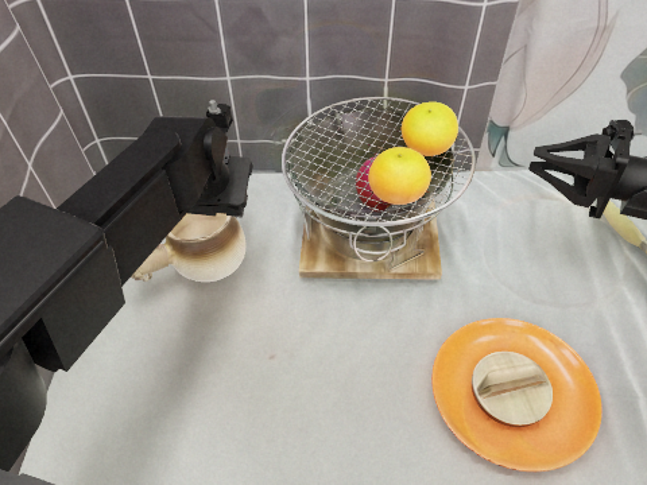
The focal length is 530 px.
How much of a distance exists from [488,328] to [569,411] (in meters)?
0.14

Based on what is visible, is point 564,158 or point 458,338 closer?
point 564,158

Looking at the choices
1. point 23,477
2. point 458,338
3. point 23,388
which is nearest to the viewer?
point 23,477

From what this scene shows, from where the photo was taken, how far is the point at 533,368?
2.165 ft

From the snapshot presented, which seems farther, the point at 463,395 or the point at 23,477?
the point at 463,395

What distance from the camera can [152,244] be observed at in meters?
0.49

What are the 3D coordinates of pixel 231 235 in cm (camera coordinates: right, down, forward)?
(-13.2, -1.1, 75.6)

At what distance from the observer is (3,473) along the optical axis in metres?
0.29

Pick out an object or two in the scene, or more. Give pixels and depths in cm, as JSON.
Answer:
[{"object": "orange coloured plate", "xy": [535, 449], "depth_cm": 61.1}, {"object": "yellow-orange citrus fruit", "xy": [427, 139], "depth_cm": 67.3}, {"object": "square brown wooden board", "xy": [339, 266], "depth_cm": 77.4}]

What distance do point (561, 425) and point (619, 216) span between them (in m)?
0.35

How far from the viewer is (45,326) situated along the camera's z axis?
36.3cm

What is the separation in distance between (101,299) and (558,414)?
0.54 m

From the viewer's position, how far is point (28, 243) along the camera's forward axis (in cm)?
37.5

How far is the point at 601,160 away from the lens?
0.62 metres

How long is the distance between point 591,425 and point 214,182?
0.52 metres

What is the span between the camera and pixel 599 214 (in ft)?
2.21

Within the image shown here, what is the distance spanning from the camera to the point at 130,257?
46.4 cm

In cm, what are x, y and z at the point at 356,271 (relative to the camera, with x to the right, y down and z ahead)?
(4.8, 4.2, 76.5)
